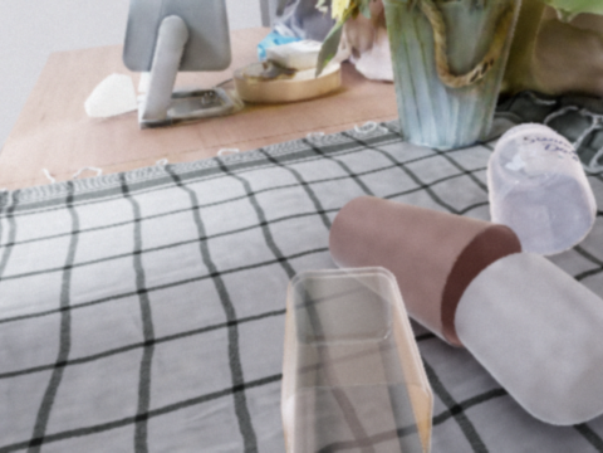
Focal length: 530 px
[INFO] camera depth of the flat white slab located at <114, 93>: 0.814 m
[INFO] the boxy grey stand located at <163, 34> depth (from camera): 0.710 m
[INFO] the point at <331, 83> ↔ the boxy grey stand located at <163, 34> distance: 0.272 m
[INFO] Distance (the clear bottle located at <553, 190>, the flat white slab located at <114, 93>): 0.662 m
